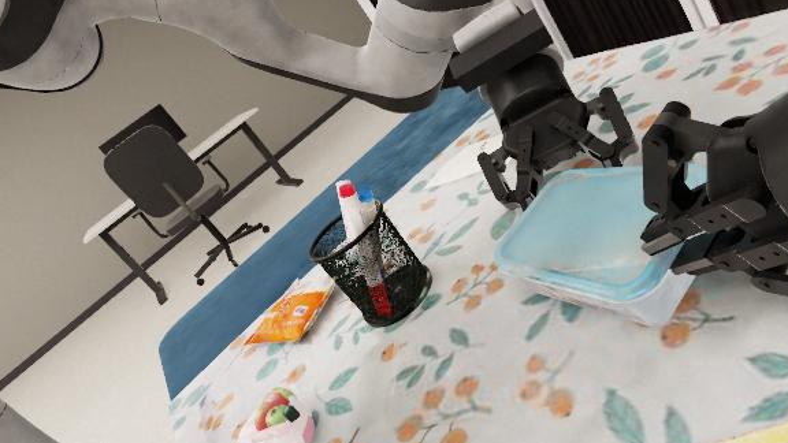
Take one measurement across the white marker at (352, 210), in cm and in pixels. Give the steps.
True size ~ 4.9 cm
Edge pixels: (344, 184), (360, 233)
Apparent size = sqrt((360 - 344)**2 + (233 - 184)**2) = 52 px
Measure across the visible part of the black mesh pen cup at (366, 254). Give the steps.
True size ~ 12.8 cm
Edge pixels: (334, 218), (414, 308)
Apparent size = sqrt((414 - 334)**2 + (308 - 218)**2) = 120 px
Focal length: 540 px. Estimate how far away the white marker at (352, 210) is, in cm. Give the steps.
Distance = focal length * true size / apparent size = 540 * 4.9 / 52 = 50.9 cm
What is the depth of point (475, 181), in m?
0.68
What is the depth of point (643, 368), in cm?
32.2
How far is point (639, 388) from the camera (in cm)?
31.3
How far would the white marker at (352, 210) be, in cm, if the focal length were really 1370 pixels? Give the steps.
Distance = focal length * true size / apparent size = 1370 * 4.9 / 52 = 129.1 cm
